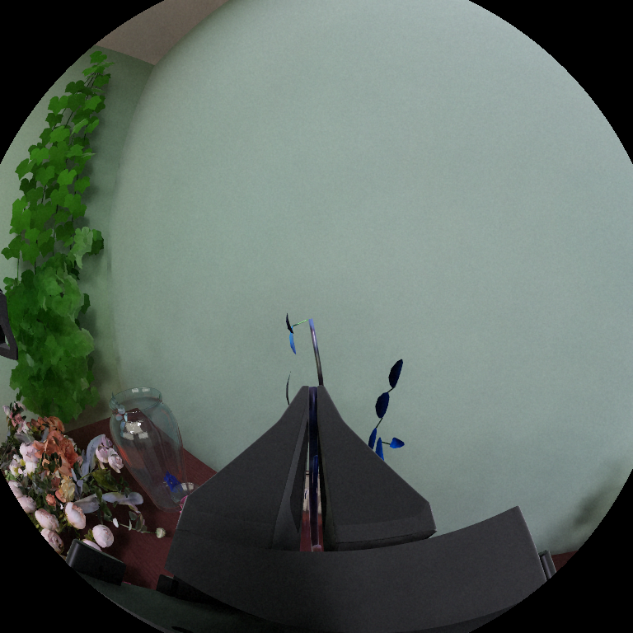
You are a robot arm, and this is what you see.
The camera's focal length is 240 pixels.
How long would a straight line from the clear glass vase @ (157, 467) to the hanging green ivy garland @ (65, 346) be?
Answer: 52.9cm
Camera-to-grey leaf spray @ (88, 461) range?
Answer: 18.1cm
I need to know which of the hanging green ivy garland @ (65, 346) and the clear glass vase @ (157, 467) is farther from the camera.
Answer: the hanging green ivy garland
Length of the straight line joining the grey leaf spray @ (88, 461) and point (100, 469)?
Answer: 3.7cm
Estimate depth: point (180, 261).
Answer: 33.8cm
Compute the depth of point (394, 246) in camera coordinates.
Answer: 19.0cm
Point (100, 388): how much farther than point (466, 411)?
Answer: 40.2cm
